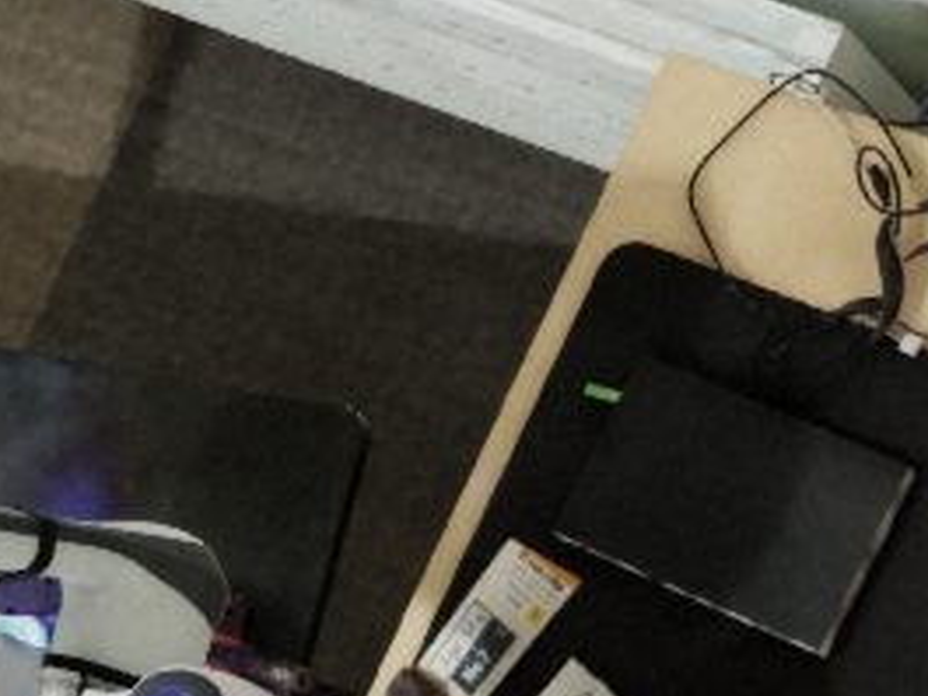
(1) Could you estimate how far the flat rectangular slab is from the camera?
(a) 0.43 m
(b) 3.08 m
(c) 1.60 m
(d) 0.83 m
Solution: (b) 3.08 m
(2) Any idea how wide the flat rectangular slab is?
(a) 0.07 m
(b) 0.14 m
Solution: (b) 0.14 m
(3) depth of the flat packaging
(a) 1.45 m
(b) 6.88 m
(c) 0.67 m
(d) 3.16 m
Solution: (d) 3.16 m
